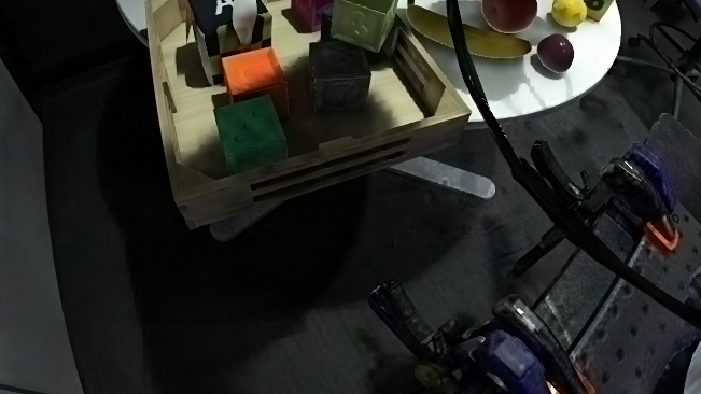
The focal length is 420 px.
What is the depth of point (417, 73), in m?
0.46
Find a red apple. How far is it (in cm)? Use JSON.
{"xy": [506, 0], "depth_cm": 51.0}
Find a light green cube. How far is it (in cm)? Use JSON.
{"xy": [362, 2], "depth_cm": 39.0}
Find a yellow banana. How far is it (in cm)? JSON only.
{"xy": [508, 48], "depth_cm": 50.7}
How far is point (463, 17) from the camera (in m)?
0.58
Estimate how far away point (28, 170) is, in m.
1.02
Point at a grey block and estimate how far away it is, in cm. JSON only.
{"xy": [347, 82], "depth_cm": 41.0}
